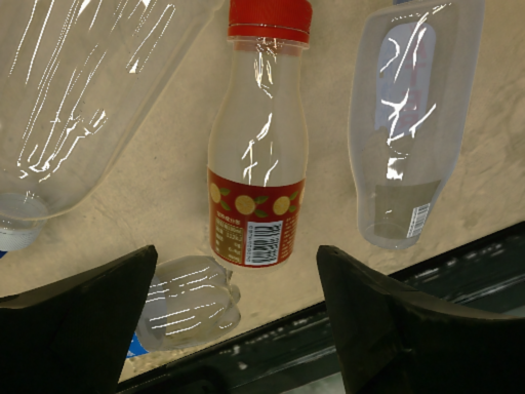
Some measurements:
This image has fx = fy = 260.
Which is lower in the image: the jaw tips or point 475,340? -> Point 475,340.
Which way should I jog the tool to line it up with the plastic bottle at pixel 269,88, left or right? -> Right.
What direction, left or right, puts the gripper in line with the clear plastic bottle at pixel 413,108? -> Right.
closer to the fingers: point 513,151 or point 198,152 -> Point 198,152.
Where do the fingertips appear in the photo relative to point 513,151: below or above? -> Below.
